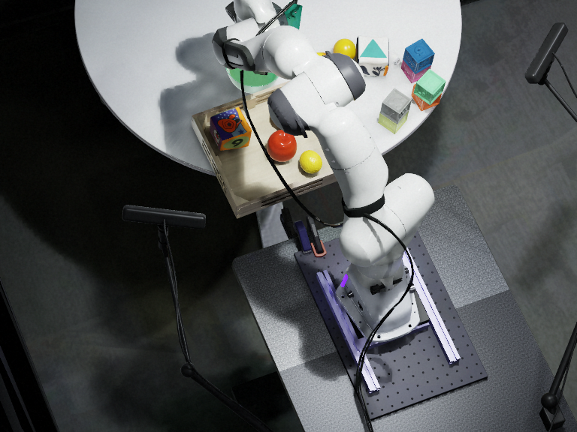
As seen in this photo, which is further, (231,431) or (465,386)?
(231,431)

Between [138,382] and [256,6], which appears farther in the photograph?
[138,382]

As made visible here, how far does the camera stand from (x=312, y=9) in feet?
15.397

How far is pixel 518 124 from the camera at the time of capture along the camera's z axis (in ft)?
17.853

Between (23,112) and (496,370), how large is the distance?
1820 mm

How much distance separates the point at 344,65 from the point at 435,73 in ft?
2.324

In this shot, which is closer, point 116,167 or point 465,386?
point 465,386

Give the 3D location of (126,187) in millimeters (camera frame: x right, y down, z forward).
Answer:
(-473, -85, 5262)

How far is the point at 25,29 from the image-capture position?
5.482m

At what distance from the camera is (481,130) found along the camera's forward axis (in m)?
5.425

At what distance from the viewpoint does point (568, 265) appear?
205.94 inches

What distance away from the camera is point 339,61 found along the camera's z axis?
3.845 m

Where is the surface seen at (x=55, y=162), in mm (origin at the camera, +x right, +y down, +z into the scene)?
(-685, -158, 5286)

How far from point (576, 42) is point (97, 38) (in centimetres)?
169.8

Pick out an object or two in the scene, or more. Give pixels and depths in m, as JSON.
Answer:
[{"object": "yellow fruit", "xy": [308, 165], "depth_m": 4.426}, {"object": "grey cube", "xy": [401, 106], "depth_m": 4.457}, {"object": "blue block", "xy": [418, 55], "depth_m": 4.526}, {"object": "light green block", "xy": [382, 120], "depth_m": 4.531}, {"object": "white shape cube", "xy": [375, 55], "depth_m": 4.545}, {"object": "colourful activity cube", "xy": [232, 132], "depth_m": 4.418}]

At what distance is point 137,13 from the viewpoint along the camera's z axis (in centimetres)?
465.5

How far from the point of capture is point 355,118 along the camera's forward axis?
3.812 m

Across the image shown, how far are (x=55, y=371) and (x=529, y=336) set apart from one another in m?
1.408
